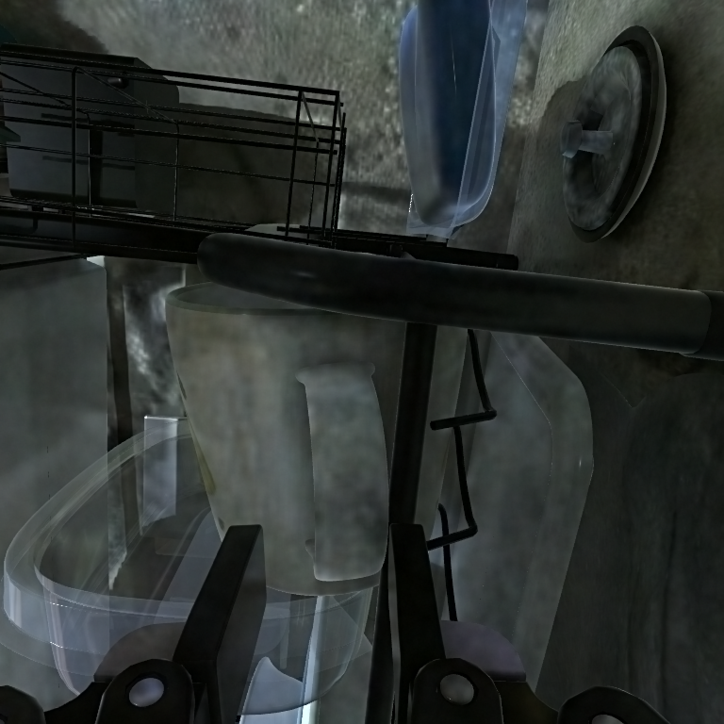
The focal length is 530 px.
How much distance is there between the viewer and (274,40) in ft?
1.160

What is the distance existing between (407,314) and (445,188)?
0.075 m

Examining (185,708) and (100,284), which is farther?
(100,284)

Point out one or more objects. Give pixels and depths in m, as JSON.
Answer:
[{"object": "sink stopper", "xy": [589, 142], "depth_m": 0.215}]

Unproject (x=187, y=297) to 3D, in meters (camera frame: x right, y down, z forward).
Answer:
(-0.065, -0.024, 0.198)

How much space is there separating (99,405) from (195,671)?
298mm

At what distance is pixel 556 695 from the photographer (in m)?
0.220

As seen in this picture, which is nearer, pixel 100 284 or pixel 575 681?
pixel 575 681

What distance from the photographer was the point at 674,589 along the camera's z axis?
0.424 ft

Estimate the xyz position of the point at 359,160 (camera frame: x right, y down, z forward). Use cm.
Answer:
(-0.2, -14.2, 37.4)

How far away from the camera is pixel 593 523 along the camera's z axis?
0.197m

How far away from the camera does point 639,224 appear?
0.199 meters

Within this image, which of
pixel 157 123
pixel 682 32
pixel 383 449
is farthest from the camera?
pixel 157 123

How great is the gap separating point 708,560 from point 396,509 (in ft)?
0.240

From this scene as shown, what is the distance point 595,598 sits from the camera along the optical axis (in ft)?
0.600

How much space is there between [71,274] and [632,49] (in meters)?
0.281

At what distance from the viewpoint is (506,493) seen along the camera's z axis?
0.725 feet

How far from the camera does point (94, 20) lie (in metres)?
0.353
